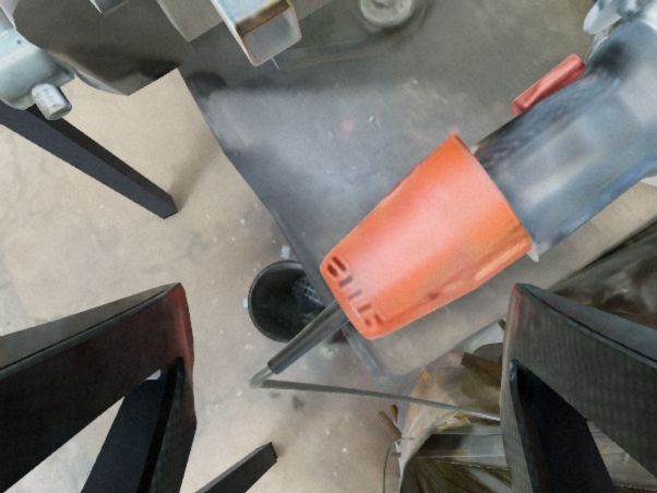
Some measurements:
Input: What's the approach-axis offset to the spot at (584, 177) from the fingertips?
Output: It's 0.170 m.
Input: What's the approach-axis offset to the spot at (122, 16) from the fingertips?
Output: It's 0.248 m.
Input: What's the approach-axis offset to the spot at (465, 216) from the fingertips?
Output: It's 0.159 m.
Input: In the camera on the hand, the spot at (122, 16) is how much up or down from the gripper center line?
Output: Approximately 0.024 m up.
Input: Is the pointing axis of your fingers within 0.044 m of the spot at (465, 216)?
Output: No.
Input: Relative to the gripper, how far over to the left or right is the spot at (122, 16)?
Output: 0.119 m to the left or so.
